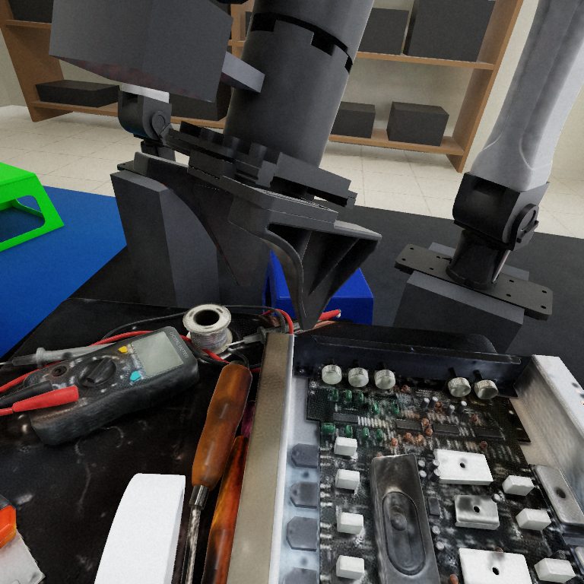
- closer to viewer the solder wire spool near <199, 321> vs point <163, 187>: solder wire spool near <199, 321>
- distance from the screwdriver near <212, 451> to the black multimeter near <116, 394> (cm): 9
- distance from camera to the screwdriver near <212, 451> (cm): 24
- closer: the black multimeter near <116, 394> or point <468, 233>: black multimeter near <116, 394>
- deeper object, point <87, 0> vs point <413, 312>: point <413, 312>
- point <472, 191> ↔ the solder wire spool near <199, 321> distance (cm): 34
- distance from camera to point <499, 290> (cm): 46
